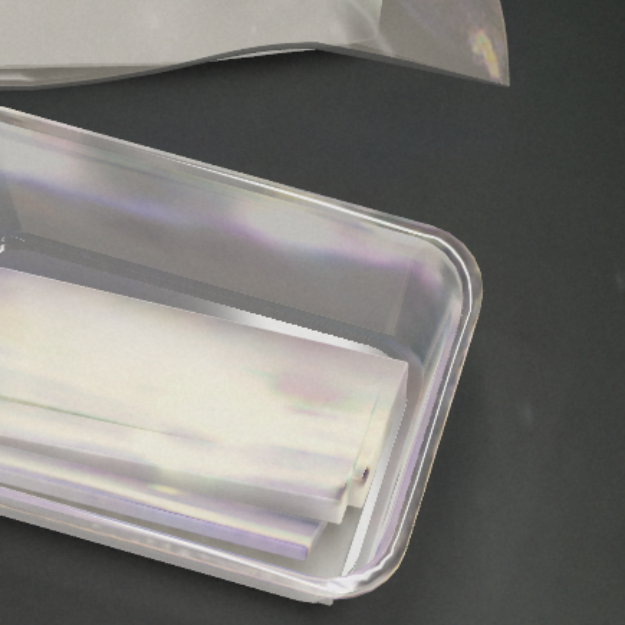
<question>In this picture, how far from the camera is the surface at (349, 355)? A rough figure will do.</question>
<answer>137 centimeters.</answer>
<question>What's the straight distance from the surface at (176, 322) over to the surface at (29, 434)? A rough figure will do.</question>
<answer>6 centimeters.</answer>
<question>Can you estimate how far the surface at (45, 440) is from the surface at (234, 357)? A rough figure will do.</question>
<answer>6 centimeters.</answer>
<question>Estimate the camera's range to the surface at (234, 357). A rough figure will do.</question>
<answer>136 centimeters.</answer>
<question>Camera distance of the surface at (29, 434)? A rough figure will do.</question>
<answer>134 centimeters.</answer>
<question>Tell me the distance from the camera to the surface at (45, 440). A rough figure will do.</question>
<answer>134 centimeters.</answer>
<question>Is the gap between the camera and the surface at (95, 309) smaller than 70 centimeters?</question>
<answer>No.</answer>
